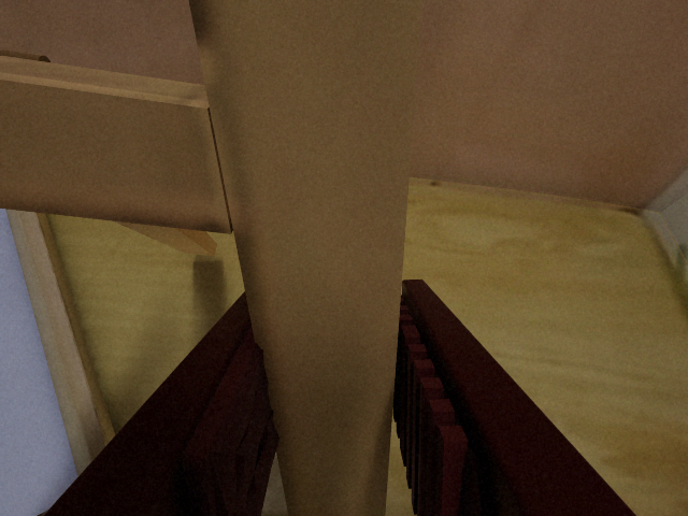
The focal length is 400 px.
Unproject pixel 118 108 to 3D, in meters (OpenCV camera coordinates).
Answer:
(-0.020, -0.013, 0.036)

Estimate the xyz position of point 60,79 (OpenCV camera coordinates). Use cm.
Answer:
(-2.6, -1.7, 3.7)

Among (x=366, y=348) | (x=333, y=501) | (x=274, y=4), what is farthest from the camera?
(x=333, y=501)

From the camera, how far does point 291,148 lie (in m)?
0.038

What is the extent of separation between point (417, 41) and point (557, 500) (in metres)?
0.035

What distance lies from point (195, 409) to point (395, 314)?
0.024 m

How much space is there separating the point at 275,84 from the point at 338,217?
14 millimetres

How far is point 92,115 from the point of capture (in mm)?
36

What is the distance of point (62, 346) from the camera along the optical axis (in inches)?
8.47

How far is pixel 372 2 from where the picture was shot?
32 millimetres

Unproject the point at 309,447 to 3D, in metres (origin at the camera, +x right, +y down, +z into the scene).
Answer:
(-0.006, 0.030, 0.064)

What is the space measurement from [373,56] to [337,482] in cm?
6.6

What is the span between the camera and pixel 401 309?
63mm

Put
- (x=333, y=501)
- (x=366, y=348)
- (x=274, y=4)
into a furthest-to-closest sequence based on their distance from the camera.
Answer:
(x=333, y=501)
(x=366, y=348)
(x=274, y=4)

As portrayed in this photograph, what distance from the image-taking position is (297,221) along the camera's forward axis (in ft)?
0.138

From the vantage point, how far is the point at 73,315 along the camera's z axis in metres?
0.235

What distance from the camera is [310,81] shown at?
35mm

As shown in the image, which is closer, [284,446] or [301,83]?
[301,83]

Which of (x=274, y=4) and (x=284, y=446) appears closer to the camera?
(x=274, y=4)

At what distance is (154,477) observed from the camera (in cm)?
2.9

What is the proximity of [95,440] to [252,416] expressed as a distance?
19.9 centimetres

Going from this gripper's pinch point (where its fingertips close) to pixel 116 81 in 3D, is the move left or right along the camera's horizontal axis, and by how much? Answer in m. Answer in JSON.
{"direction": "left", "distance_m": 0.021}

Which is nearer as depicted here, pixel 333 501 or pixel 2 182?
pixel 2 182

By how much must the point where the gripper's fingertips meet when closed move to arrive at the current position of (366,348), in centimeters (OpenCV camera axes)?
(0.4, -0.3, -2.4)

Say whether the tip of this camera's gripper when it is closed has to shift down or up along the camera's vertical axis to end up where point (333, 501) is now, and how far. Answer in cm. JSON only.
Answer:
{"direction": "down", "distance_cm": 2.9}

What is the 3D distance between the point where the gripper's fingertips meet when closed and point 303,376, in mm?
22
